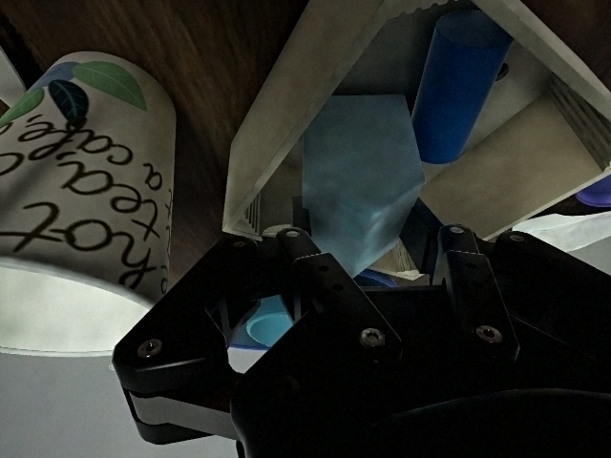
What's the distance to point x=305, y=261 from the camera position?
98 mm
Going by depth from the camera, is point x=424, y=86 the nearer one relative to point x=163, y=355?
no
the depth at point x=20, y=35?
147 mm
